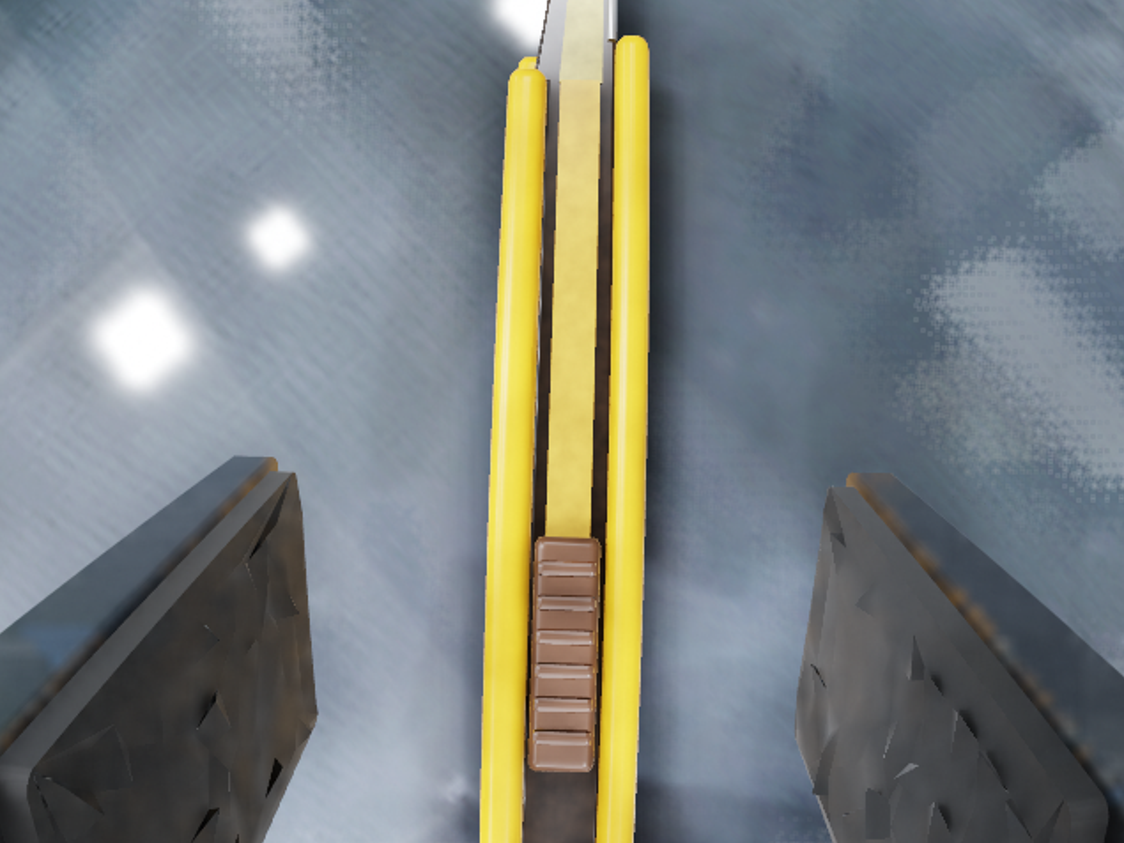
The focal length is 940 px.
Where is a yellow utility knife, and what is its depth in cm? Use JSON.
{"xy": [592, 293], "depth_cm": 9.8}
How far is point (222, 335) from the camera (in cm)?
10.7
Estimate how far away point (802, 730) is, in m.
0.076
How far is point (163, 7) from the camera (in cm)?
11.2
